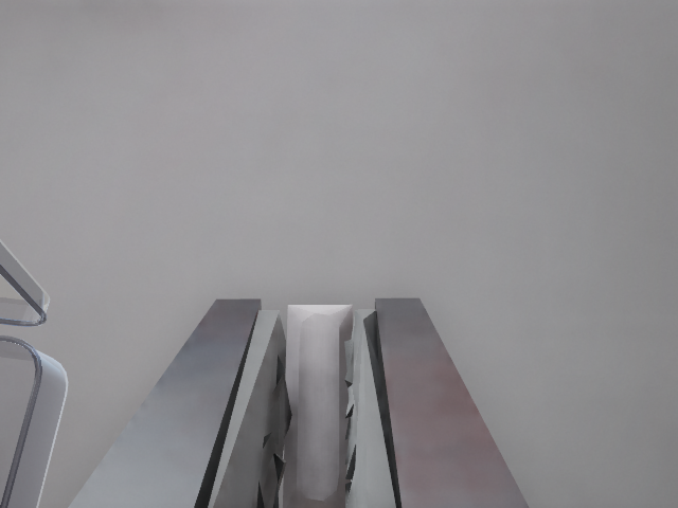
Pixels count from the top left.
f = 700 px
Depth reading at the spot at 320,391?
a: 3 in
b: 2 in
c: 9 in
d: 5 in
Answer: a
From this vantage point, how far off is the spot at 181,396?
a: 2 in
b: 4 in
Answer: a
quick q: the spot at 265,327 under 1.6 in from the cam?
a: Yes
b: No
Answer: b
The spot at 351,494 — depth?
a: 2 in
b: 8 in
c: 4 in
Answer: a
